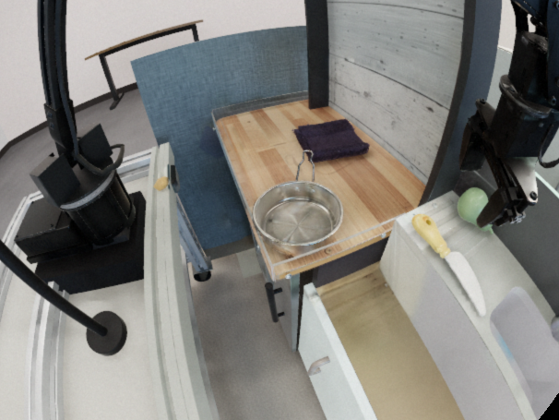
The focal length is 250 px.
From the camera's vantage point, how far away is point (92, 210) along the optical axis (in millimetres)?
238

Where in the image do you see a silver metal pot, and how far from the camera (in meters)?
[313, 215], 0.296 meters

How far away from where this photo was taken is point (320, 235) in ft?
0.90

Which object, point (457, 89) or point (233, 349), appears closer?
point (457, 89)

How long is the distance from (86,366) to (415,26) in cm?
58.5

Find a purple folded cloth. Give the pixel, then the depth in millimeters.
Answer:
[336, 144], 384 millimeters

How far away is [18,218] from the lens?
1.100 ft

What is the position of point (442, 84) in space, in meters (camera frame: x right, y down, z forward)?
(0.196, -0.141, 0.226)

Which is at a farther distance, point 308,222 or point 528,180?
point 308,222

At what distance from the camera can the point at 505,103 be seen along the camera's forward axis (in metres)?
0.10

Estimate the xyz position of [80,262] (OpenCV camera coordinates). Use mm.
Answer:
(-266, 78, 259)

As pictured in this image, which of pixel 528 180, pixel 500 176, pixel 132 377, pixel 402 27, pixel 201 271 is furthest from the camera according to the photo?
pixel 201 271

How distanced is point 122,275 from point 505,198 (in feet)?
1.32

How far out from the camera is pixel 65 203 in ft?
0.68

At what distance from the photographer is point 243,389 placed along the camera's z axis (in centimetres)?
55.9

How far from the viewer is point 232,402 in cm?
53.2

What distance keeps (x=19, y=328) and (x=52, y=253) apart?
17.1 centimetres

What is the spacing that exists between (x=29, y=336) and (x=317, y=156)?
48.7 centimetres

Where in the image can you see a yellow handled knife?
(464, 273)

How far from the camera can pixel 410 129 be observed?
1.016 ft
